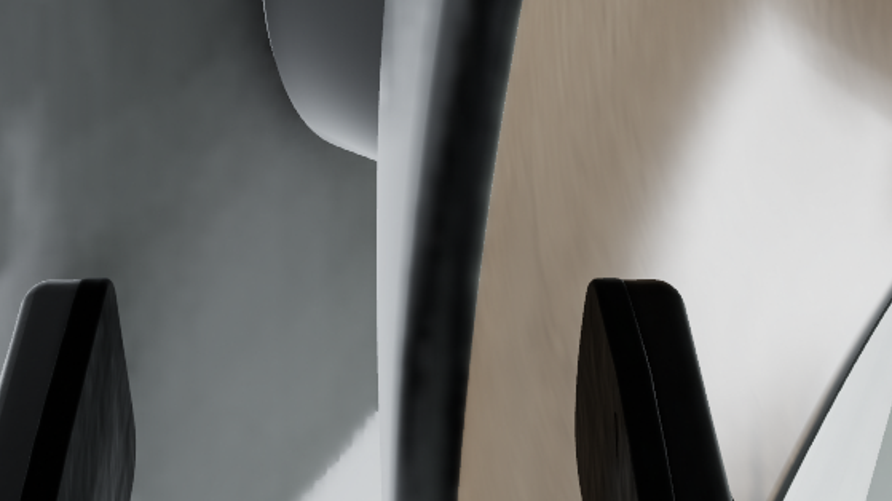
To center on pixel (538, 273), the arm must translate right.
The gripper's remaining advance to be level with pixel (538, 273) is 0.054 metres.
